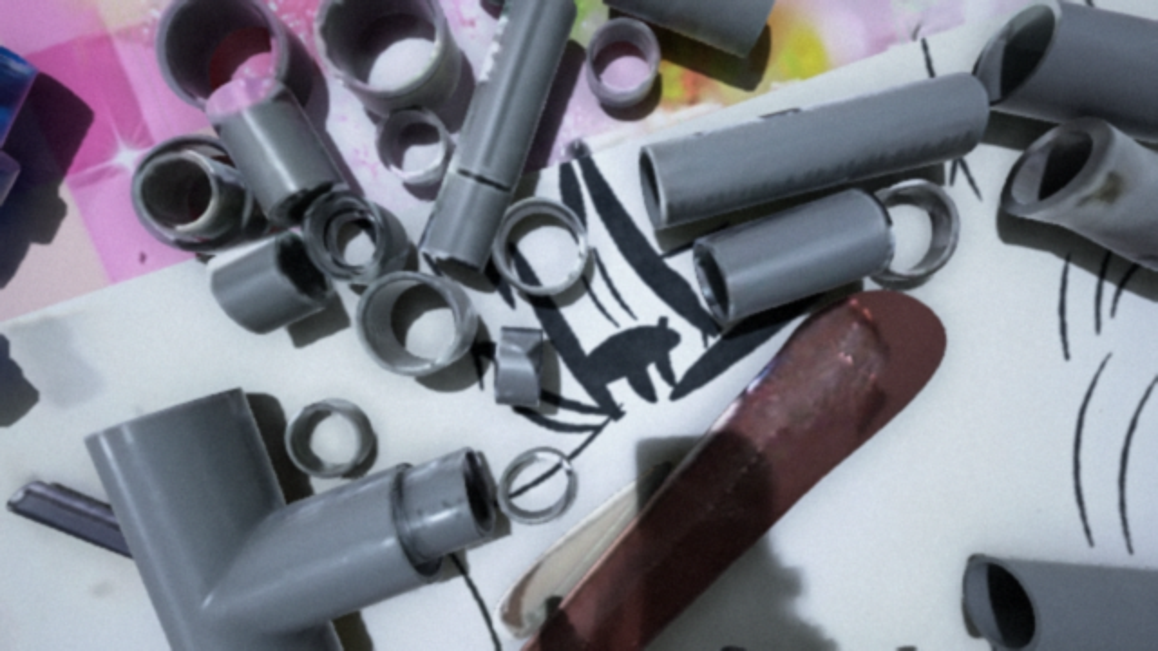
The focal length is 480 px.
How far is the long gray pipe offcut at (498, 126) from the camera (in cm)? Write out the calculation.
True size ≈ 1.9 cm
Edge pixels: (467, 115), (531, 139)
Apparent size = sqrt((531 - 467)^2 + (139 - 115)^2) = 68 px
Distance from the camera = focal length * true size / apparent size = 480 * 1.9 / 68 = 13.4 cm
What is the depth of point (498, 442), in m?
0.153
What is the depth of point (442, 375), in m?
0.151
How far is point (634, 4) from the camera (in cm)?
13.5
